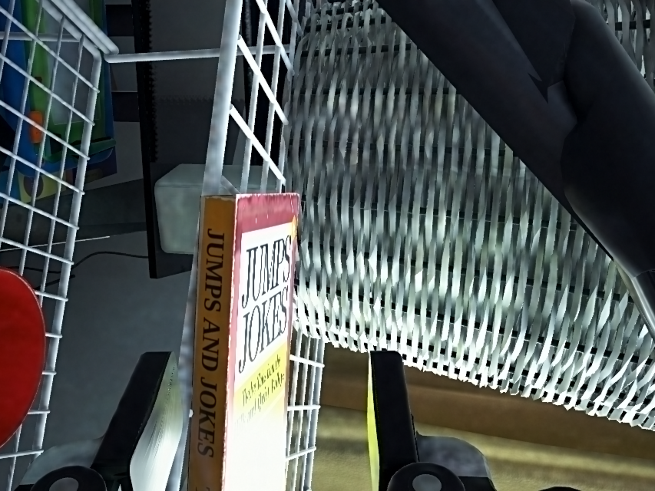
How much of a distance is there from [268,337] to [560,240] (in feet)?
0.427

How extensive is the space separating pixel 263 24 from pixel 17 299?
0.159 meters

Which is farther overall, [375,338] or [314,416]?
[314,416]

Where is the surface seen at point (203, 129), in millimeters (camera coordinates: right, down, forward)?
(-185, -174, 1048)

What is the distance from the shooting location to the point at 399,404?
0.428 ft

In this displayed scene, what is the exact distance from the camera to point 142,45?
2.743 ft

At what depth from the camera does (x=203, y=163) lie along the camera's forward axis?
105.2 centimetres

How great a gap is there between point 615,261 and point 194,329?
0.194 meters

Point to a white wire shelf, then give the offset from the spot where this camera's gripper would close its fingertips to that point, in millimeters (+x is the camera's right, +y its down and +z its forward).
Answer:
[211, 163], offset (-29, -59, 88)

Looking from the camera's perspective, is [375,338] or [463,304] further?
[375,338]

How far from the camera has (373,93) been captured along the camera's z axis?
0.326 m

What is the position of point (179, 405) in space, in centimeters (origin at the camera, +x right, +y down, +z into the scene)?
(-3.3, 3.5, 15.4)

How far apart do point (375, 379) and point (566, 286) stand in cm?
18.7

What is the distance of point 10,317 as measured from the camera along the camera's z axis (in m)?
0.313

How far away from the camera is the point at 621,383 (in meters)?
0.324

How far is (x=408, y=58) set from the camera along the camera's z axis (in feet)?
1.085

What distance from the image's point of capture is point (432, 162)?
1.038ft
